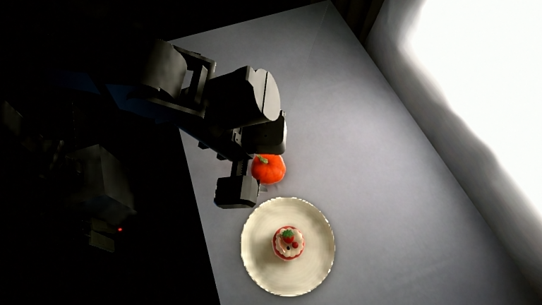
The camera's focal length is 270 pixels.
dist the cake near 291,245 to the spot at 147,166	1171mm
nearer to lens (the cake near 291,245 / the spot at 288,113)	the cake near 291,245
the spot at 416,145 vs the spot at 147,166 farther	the spot at 147,166
